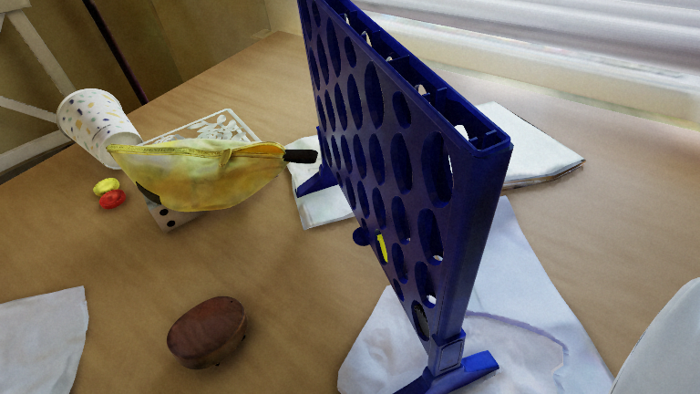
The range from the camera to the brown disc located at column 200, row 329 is 13.1 inches.
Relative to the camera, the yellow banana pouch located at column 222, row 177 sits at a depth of 16.7 inches.
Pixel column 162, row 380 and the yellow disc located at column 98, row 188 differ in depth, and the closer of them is pixel column 162, row 380.
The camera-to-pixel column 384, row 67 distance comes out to 7.4 inches.
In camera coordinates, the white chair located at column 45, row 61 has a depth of 37.3 inches.
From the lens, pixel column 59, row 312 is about 15.3 inches away.
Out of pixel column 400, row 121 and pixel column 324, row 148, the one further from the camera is pixel column 324, row 148.
